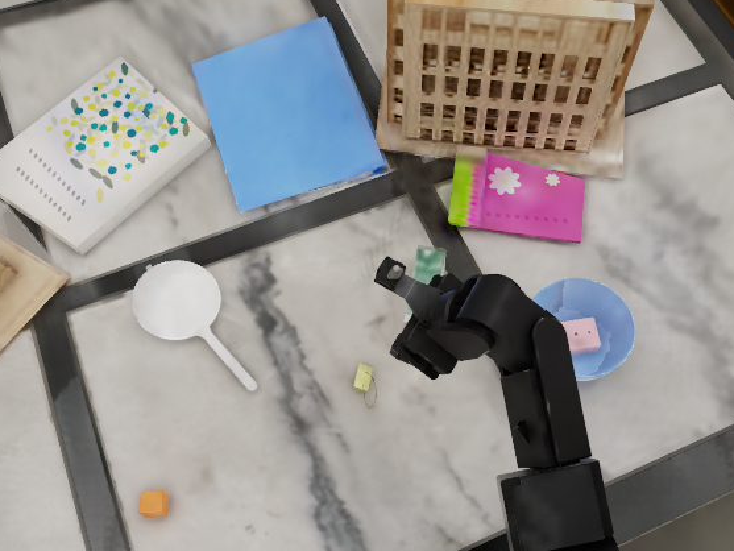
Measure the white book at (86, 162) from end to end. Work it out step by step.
Physical span ≈ 27.9 cm
Edges: (25, 215), (164, 96)
Span in the image = √((164 − 25)² + (215 − 96)²) = 183 px
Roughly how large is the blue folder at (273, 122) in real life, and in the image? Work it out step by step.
Physical span ≈ 24.1 cm
Edges: (216, 142), (359, 93)
Span in the image = √((359 − 216)² + (142 − 93)²) = 151 px
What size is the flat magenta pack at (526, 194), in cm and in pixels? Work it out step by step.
Physical span ≈ 20.5 cm
Edges: (452, 184), (583, 202)
Span in the image = √((583 − 452)² + (202 − 184)²) = 132 px
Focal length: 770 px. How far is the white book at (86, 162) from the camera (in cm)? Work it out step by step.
Distance from the camera = focal length × physical span ÷ span in the image = 770 × 27.9 ÷ 183 = 117.4 cm
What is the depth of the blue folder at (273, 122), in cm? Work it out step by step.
Distance from the camera = focal length × physical span ÷ span in the image = 770 × 24.1 ÷ 151 = 122.9 cm
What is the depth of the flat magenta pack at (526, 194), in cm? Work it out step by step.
Distance from the camera = focal length × physical span ÷ span in the image = 770 × 20.5 ÷ 132 = 119.6 cm
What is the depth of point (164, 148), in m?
1.175
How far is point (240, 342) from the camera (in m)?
1.077
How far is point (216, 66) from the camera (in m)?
1.253
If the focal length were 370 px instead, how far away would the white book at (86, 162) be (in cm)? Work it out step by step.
Distance from the camera = focal length × physical span ÷ span in the image = 370 × 27.9 ÷ 183 = 56.4 cm
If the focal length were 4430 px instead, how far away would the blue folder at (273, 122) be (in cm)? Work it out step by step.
Distance from the camera = focal length × physical span ÷ span in the image = 4430 × 24.1 ÷ 151 = 707.0 cm
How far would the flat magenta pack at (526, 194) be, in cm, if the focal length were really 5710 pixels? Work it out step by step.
Distance from the camera = focal length × physical span ÷ span in the image = 5710 × 20.5 ÷ 132 = 886.8 cm
